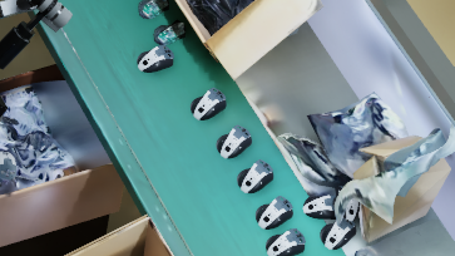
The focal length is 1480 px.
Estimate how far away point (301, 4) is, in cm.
418.6
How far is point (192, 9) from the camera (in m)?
4.417
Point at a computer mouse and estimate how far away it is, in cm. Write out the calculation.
Pixel: (280, 249)
Endpoints: (267, 252), (304, 238)
Apparent size = sqrt((304 - 267)**2 + (252 - 238)**2) = 40 px
Real size ~ 11.4 cm
Depth = focal length * real size / apparent size = 1480 * 11.4 / 40 = 421.8 cm
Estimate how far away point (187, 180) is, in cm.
420.4
